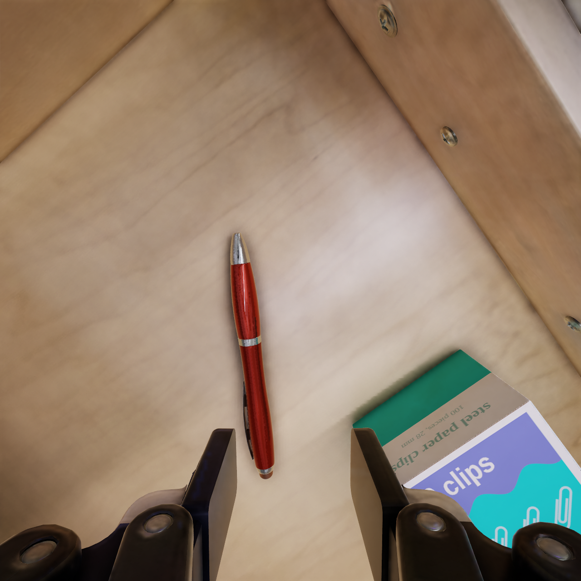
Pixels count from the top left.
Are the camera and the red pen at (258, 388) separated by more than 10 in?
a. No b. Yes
a
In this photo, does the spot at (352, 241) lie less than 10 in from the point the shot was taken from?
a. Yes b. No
a
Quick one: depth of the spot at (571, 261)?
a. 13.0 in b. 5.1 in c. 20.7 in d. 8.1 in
b
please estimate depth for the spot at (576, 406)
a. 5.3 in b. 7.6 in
b
